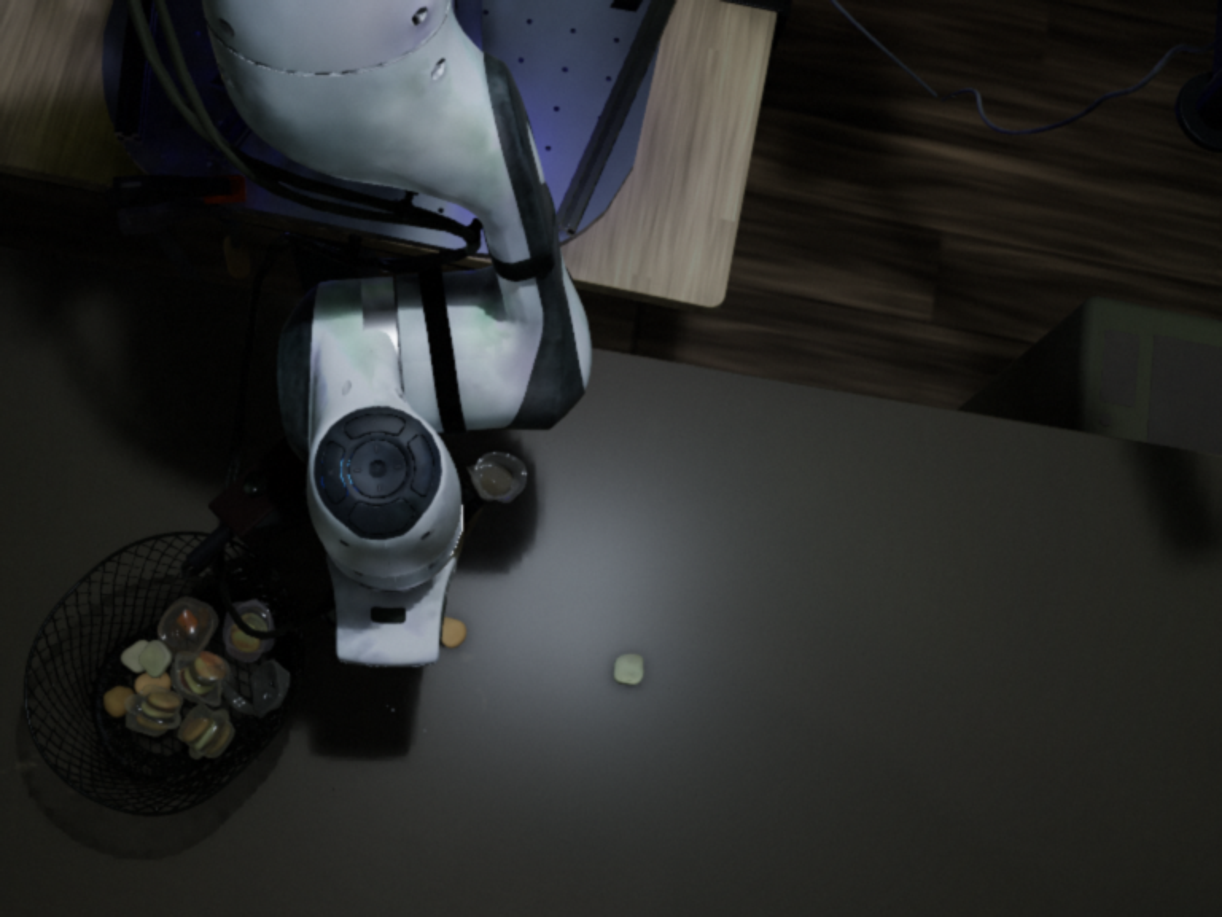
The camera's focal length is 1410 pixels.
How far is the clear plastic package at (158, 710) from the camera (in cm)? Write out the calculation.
Actual span ≈ 4.1 cm
Edges: (124, 707), (179, 713)
Span in the image = √((179 - 124)² + (713 - 707)²) = 55 px
Depth = focal length · actual span / span in the image = 1410 · 4.1 / 55 = 105.1 cm
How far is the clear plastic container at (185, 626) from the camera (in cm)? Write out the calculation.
Actual span ≈ 4.0 cm
Edges: (167, 608), (204, 646)
Span in the image = √((204 - 167)² + (646 - 608)²) = 53 px
Depth = focal length · actual span / span in the image = 1410 · 4.0 / 53 = 106.4 cm
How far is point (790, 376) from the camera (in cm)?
215.1
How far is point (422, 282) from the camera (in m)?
0.818
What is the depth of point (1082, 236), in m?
2.258
